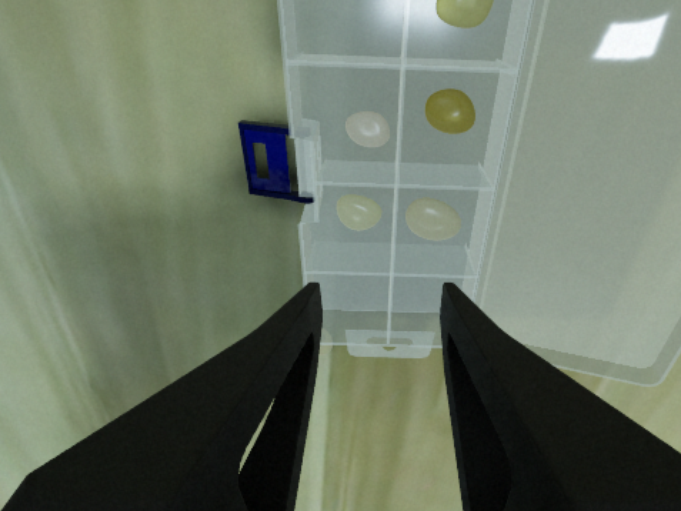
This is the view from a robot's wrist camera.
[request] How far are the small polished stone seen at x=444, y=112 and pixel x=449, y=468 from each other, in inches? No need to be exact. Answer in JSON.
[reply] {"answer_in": 9}
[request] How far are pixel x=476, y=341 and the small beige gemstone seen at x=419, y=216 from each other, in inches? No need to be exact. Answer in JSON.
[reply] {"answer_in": 3}
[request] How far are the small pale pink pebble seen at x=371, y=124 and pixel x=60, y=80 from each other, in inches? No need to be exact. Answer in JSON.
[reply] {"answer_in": 4}
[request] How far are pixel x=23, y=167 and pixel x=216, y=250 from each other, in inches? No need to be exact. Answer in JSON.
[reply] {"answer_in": 3}
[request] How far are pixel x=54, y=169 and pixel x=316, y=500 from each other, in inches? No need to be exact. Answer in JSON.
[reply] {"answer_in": 10}
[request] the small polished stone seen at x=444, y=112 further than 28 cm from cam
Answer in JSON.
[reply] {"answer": false}
